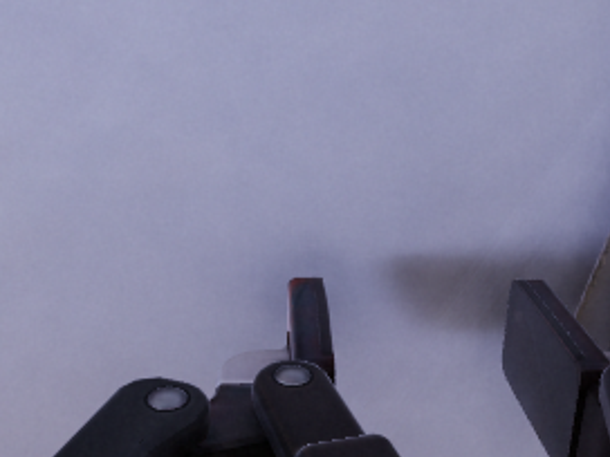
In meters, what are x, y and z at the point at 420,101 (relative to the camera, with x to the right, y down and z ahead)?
(0.021, -0.023, 0.153)

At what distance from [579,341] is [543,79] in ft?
0.154

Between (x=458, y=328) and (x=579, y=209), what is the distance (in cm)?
3.8

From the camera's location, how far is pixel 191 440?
0.113m

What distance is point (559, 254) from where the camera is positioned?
174 millimetres

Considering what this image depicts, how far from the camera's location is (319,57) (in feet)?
0.481

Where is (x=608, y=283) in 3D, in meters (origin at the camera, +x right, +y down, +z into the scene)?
(0.063, 0.011, 0.174)

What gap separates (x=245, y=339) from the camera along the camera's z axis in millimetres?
185

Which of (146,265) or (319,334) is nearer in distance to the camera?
(319,334)

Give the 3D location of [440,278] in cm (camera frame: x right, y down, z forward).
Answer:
(2.9, 1.1, 17.7)

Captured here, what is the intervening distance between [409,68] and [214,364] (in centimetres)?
8.2

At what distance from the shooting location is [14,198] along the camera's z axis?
16.1cm

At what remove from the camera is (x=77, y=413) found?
0.197 m

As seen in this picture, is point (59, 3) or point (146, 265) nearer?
point (59, 3)

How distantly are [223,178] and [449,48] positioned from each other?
0.161 feet

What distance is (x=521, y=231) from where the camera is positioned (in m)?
0.171

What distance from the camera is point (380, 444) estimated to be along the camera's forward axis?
0.333 feet

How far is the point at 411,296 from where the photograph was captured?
0.590 ft

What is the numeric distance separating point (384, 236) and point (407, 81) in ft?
0.114

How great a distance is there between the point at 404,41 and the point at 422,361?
0.079 m
